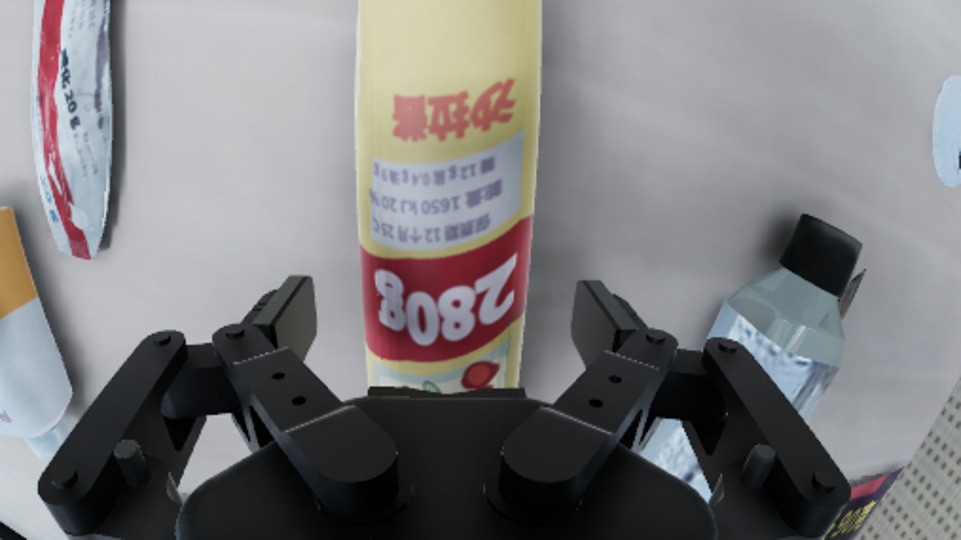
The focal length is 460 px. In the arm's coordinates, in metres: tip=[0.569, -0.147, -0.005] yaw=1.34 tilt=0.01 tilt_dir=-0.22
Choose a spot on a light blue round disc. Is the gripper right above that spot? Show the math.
Light blue round disc: pixel (948, 108)
Going straight down, the gripper lands at: (444, 260)
Error right in the picture: about 0.308 m
Error up in the picture: about 0.105 m
Picture right, in the arm's axes = (cos(yaw), sin(yaw)) = (cos(1.34), sin(1.34)) = (0.229, 0.973)
Picture up, in the arm's axes = (-sin(yaw), cos(yaw)) = (-0.973, 0.229)
Move = error right * picture right + error up * picture up = 0.308 * (0.229, 0.973) + 0.105 * (-0.973, 0.229) = (-0.032, 0.324) m
New position = tip + move = (0.569, -0.147) + (-0.032, 0.324) = (0.537, 0.177) m
Length of the move = sqrt((-0.032)^2 + 0.324^2) = 0.326 m
Lined up (within 0.02 m)? 0.326 >= 0.02, so no
